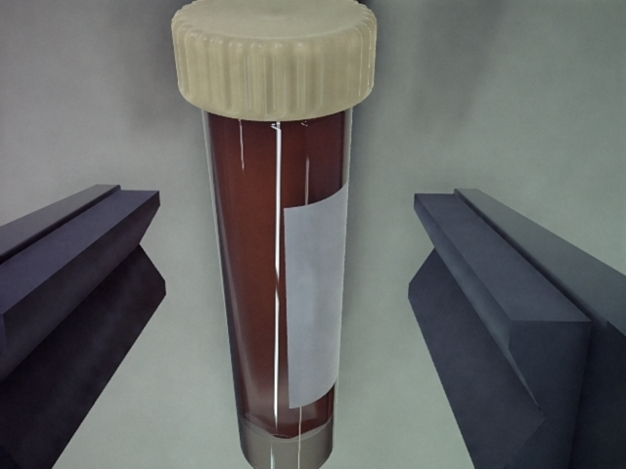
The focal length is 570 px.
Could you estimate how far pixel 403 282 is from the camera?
0.490 feet

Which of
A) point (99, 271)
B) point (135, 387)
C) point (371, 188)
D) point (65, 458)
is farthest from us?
point (65, 458)

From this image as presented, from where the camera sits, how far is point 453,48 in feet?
0.377

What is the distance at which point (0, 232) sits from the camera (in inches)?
2.98

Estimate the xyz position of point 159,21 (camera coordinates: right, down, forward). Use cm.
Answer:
(-3.0, -4.2, 11.2)

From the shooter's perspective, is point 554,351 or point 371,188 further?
point 371,188

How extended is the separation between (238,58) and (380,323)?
95 mm

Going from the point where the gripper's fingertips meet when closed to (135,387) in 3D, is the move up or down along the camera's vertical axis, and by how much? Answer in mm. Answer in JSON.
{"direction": "down", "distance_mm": 45}

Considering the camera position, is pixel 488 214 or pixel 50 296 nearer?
pixel 50 296

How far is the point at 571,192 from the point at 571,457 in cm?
9.0

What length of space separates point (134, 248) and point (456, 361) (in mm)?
62

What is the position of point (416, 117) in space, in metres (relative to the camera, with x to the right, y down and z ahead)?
(0.022, -0.025, 0.123)

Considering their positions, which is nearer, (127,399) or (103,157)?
(103,157)

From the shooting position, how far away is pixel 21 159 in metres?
0.130

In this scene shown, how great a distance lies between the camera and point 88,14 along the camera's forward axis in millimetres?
112

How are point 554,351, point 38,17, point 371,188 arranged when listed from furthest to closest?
point 371,188 → point 38,17 → point 554,351

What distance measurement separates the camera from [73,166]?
0.131m

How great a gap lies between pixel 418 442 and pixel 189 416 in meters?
0.075

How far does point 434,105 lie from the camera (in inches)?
4.79

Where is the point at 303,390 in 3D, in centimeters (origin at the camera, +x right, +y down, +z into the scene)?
(-0.2, 3.6, 13.2)

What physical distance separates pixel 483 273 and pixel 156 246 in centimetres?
9.8

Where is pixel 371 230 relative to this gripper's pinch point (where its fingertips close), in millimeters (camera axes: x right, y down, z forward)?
(19, -3, 29)

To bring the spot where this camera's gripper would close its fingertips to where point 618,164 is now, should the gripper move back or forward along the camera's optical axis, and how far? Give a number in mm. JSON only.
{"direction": "forward", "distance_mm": 18}

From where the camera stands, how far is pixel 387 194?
0.441 ft

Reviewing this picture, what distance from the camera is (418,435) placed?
185mm

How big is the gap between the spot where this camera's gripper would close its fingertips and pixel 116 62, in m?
0.051

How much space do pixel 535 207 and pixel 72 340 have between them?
0.106 metres
